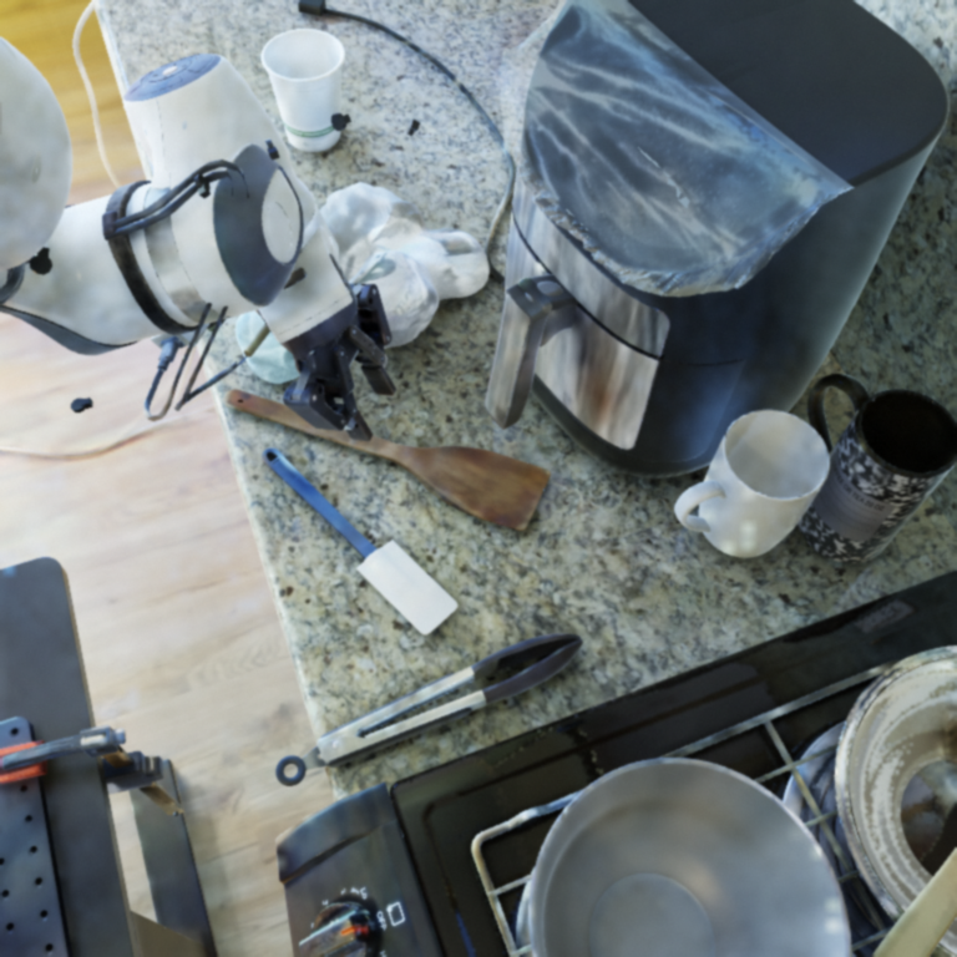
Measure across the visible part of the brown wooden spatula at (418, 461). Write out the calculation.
Physical size ≈ 32.3 cm
Edges: (224, 397), (538, 501)
Size in pixels = √((538 − 224)² + (501 − 397)²) = 331 px
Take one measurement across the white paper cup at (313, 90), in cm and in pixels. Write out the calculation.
Physical size ≈ 7.4 cm
Edges: (273, 90), (341, 90)
Size in pixels = 341 − 273 = 68 px
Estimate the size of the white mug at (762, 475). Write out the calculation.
Physical size ≈ 13.7 cm
Edges: (713, 545), (802, 420)
Size in pixels = √((802 − 713)² + (545 − 420)²) = 153 px
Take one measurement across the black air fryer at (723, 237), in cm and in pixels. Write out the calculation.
Physical size ≈ 29.6 cm
Edges: (508, 228), (884, 245)
Size in pixels = √((884 − 508)² + (245 − 228)²) = 376 px
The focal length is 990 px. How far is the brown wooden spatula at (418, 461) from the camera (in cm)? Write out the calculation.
Distance = focal length × physical size ÷ size in pixels = 990 × 32.3 ÷ 331 = 96.6 cm
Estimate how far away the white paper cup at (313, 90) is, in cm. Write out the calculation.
Distance = focal length × physical size ÷ size in pixels = 990 × 7.4 ÷ 68 = 107.7 cm
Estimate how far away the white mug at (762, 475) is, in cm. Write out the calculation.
Distance = focal length × physical size ÷ size in pixels = 990 × 13.7 ÷ 153 = 88.6 cm
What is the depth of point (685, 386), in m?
0.80
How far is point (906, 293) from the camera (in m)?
0.89
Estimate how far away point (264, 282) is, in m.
0.63
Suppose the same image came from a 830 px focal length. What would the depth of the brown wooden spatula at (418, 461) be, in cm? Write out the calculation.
Distance = focal length × physical size ÷ size in pixels = 830 × 32.3 ÷ 331 = 81.0 cm
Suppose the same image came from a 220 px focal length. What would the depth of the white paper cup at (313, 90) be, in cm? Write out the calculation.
Distance = focal length × physical size ÷ size in pixels = 220 × 7.4 ÷ 68 = 23.9 cm
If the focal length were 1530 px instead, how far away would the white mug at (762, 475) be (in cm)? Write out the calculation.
Distance = focal length × physical size ÷ size in pixels = 1530 × 13.7 ÷ 153 = 137.0 cm
